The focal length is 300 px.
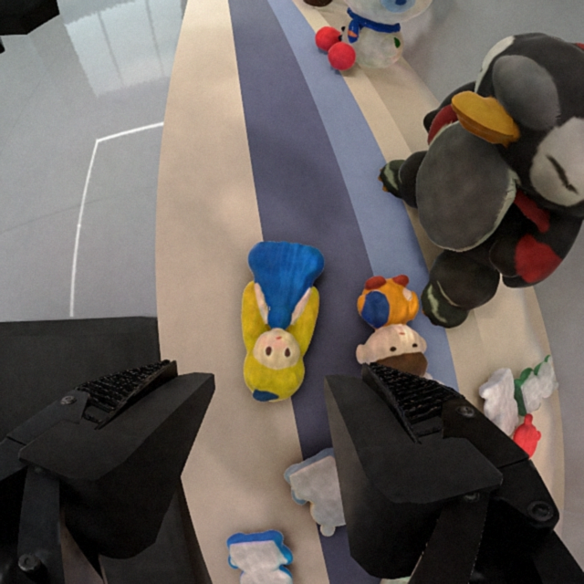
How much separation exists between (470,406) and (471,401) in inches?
6.14

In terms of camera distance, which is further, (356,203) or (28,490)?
(356,203)

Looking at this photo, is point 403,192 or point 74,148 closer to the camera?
point 403,192

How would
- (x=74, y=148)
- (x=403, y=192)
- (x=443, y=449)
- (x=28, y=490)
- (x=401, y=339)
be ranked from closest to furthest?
1. (x=28, y=490)
2. (x=443, y=449)
3. (x=401, y=339)
4. (x=403, y=192)
5. (x=74, y=148)

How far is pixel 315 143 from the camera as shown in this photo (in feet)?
0.82

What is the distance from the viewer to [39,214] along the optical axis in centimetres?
66.6

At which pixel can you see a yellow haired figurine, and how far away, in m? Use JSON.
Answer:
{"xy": [276, 337], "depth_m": 0.166}

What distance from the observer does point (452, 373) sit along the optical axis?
19.5 centimetres

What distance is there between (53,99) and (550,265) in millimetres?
1650

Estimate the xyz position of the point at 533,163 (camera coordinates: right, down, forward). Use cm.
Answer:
(10.2, -5.4, 8.9)

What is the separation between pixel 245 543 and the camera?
5.30 inches

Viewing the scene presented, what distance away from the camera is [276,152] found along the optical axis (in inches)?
9.53

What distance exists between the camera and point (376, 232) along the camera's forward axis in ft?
0.74

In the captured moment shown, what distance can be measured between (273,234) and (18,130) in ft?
4.79

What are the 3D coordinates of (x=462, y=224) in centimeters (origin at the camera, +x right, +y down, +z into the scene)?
(9.2, -3.7, 14.2)

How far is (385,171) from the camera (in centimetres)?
23.4

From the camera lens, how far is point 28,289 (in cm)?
59.7

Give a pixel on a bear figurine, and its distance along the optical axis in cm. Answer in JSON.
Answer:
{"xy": [267, 549], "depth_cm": 13.2}

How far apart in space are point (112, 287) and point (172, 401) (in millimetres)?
665

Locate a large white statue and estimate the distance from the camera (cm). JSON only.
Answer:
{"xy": [373, 39], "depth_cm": 25.2}
